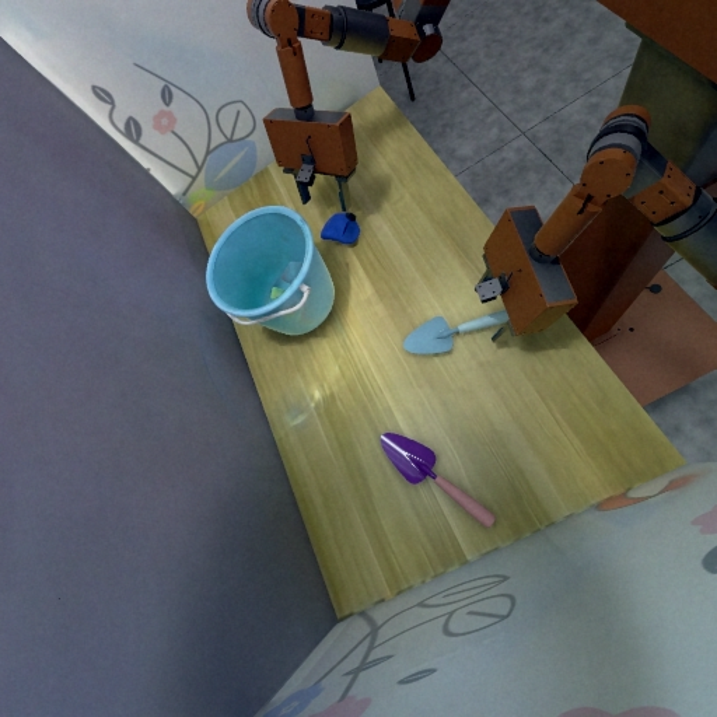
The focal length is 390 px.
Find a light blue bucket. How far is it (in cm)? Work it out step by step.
Position in the image: (244, 291)
Edges: (240, 217), (291, 334)
Size in pixels = sqrt((291 - 240)^2 + (334 - 217)^2) = 128 px
Real size ≈ 23.8 cm
Depth = focal length * real size / size in pixels = 390 * 23.8 / 128 = 72.5 cm
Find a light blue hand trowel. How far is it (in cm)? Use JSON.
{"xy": [437, 326], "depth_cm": 72.0}
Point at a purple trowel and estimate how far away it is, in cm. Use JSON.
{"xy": [415, 455], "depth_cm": 67.0}
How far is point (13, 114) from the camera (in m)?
0.549
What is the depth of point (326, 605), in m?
0.629
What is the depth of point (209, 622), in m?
0.407
